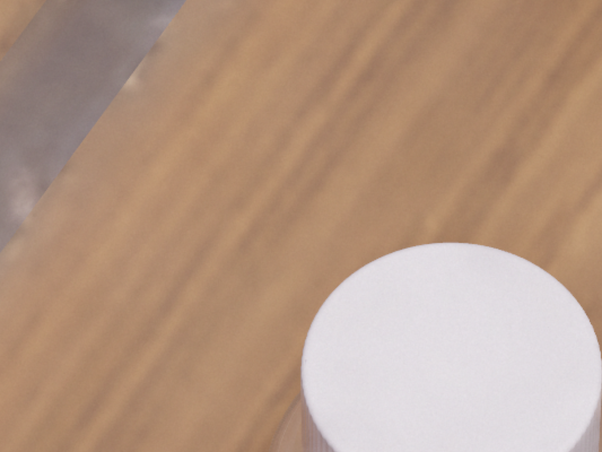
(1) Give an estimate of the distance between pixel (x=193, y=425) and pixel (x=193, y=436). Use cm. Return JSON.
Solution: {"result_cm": 0.2}
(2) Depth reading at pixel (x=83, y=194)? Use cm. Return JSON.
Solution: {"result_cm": 81.9}
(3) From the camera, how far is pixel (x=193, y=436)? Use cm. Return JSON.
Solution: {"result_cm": 79.6}
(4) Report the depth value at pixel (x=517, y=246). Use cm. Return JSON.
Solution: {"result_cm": 81.3}
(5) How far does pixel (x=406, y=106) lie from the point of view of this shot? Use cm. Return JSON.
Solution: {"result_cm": 82.6}
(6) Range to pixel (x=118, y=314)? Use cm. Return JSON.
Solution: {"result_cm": 80.7}
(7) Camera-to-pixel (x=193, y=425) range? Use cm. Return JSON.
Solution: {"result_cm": 79.7}
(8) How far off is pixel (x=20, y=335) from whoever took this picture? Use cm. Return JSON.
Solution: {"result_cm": 80.6}
